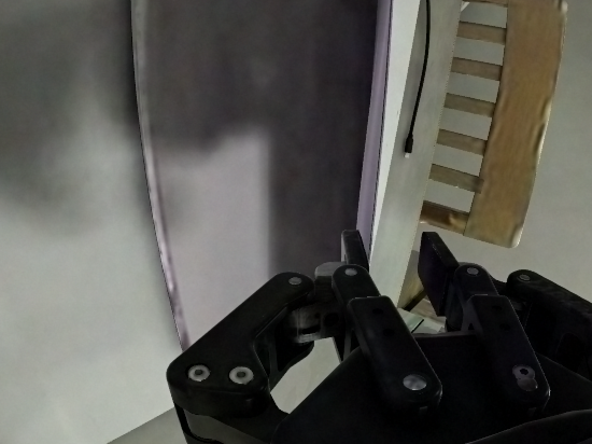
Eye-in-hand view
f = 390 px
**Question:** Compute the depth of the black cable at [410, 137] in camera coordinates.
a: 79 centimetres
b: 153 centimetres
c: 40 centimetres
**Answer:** c

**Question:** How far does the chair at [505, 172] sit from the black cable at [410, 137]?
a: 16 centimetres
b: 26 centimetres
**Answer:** b

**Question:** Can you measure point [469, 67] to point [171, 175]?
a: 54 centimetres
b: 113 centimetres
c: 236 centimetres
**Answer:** a

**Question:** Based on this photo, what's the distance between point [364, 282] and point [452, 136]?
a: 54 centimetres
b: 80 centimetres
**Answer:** a

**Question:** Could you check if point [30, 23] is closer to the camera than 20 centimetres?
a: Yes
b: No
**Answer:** a

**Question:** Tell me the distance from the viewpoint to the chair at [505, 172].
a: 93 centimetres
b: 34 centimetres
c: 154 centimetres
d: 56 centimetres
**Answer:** d

